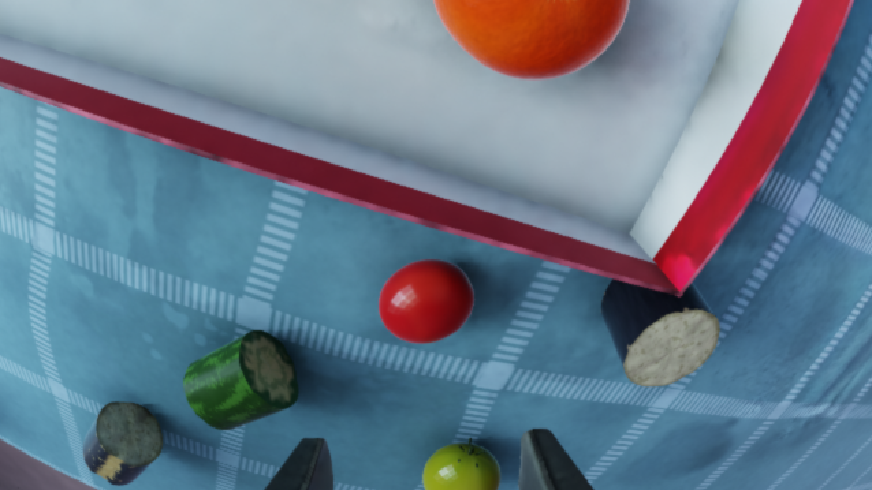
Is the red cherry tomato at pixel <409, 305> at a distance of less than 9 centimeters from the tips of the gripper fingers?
yes
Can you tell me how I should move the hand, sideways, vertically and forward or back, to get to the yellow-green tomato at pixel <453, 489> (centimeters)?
right by 1.6 / down by 9.0 / forward by 4.3
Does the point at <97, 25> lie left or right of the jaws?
left
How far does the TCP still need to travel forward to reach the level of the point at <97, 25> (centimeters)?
6.7
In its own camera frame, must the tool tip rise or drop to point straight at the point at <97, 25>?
up
